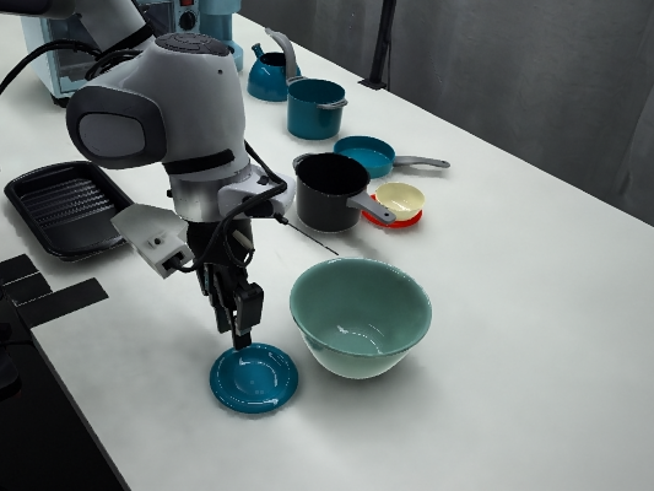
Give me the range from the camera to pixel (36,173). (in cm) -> Around 102.6 cm.
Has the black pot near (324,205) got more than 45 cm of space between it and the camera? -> Yes
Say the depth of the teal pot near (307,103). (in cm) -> It's roughly 118.6 cm from the lens.
